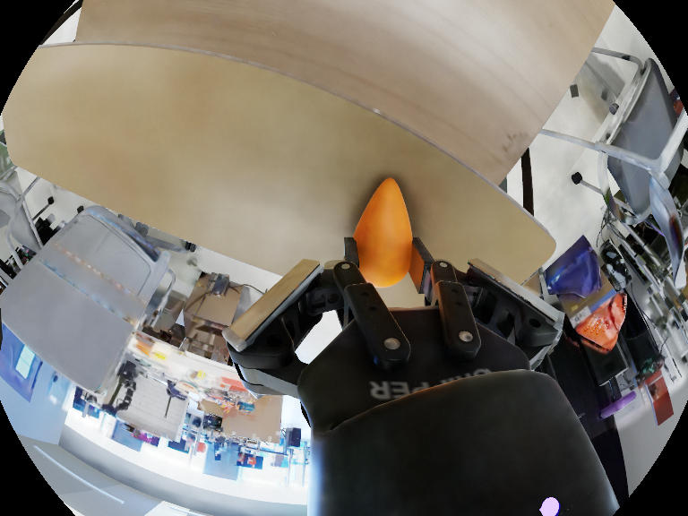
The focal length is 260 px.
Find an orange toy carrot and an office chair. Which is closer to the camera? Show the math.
Orange toy carrot: at (373, 230), depth ≈ 14.8 cm
Office chair: at (73, 331), depth ≈ 42.1 cm
Comparison: 14.8 < 42.1
Closer: orange toy carrot
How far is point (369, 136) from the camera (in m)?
0.130
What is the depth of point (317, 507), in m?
0.033
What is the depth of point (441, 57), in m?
0.185
